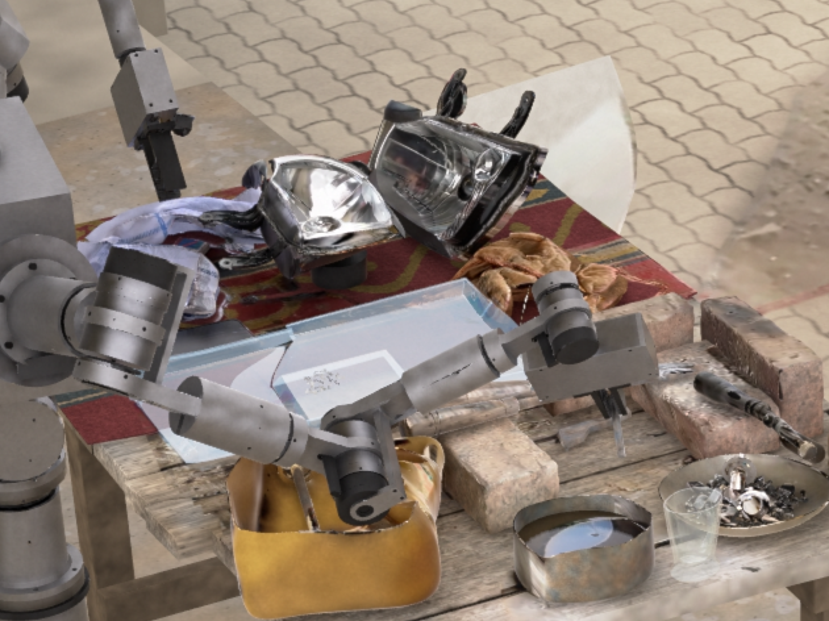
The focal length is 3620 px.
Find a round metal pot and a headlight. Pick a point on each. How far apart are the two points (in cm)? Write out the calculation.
Round metal pot: pixel (592, 569), depth ≈ 413.1 cm
Headlight: pixel (312, 198), depth ≈ 490.1 cm
Difference in the image plane ≈ 64.7 cm
Depth difference = 490.1 − 413.1 = 77.0 cm
Straight-line distance = √(difference in the image plane² + depth difference²) = √(64.7² + 77.0²) = 100.6 cm
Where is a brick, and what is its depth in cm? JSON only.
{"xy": [790, 367], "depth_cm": 441.3}
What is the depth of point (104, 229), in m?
4.90
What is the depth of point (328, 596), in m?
4.12
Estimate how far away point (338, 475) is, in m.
3.95
